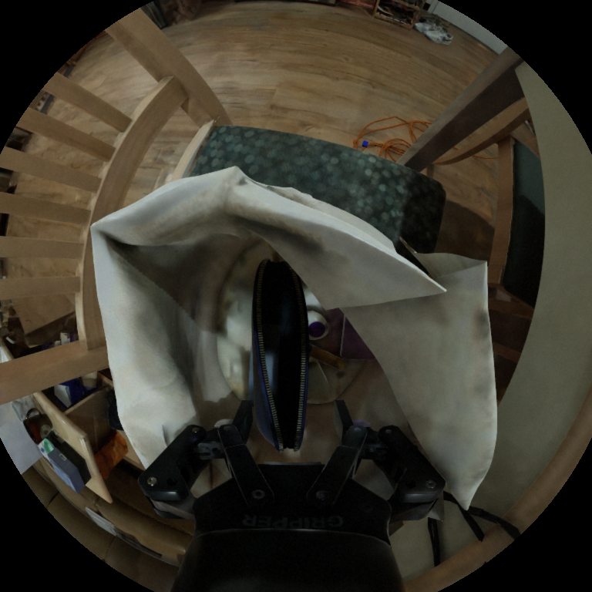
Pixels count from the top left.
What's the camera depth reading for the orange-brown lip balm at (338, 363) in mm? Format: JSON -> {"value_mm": 292}
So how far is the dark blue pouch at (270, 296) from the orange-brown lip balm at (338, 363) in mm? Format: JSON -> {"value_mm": 127}
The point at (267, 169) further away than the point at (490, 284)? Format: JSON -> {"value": false}
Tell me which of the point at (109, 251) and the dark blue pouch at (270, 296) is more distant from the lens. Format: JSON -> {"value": "dark blue pouch at (270, 296)"}
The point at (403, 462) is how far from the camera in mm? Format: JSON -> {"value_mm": 83}
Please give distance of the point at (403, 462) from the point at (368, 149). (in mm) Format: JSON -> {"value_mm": 915}
